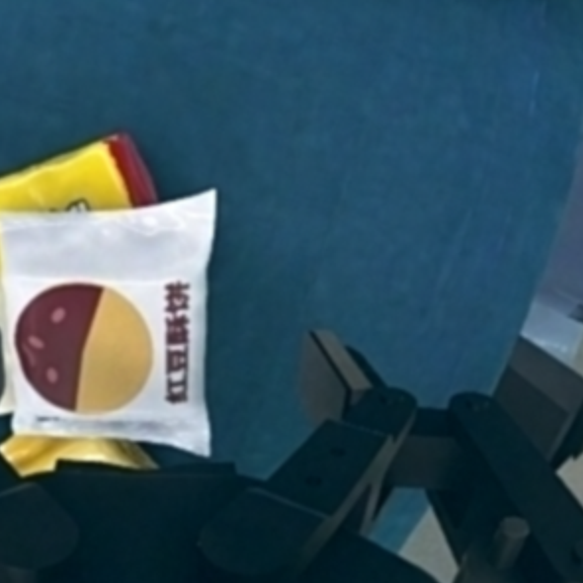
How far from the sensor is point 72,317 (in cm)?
17.4

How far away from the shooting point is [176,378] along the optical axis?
0.192 meters

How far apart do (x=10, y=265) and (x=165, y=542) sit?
0.134 metres

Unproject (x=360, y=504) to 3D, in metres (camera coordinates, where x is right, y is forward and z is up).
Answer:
(0.014, 0.093, -0.039)

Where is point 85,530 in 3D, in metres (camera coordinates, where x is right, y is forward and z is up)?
(-0.027, 0.069, -0.036)

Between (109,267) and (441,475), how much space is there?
0.124 m

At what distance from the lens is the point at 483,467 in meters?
0.094

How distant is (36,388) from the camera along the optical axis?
7.09 inches

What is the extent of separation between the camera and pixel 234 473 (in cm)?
8.9

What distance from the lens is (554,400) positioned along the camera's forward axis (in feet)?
1.408

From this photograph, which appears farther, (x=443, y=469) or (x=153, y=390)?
(x=153, y=390)

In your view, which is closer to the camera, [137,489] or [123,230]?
[137,489]

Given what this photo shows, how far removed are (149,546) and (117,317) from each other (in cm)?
11.9

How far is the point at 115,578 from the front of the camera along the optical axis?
0.203 feet

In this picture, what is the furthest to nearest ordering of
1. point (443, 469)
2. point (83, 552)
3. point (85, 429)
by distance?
point (85, 429)
point (443, 469)
point (83, 552)

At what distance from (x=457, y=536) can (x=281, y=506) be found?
5.1 centimetres

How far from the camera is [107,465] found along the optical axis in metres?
0.086
